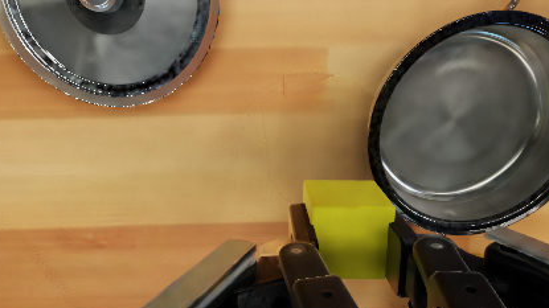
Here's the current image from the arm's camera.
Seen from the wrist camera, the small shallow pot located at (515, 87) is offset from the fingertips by 3.7 inches right.
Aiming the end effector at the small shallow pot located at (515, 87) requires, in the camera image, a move up.
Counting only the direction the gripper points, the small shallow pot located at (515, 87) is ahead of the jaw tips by 2.1 inches.
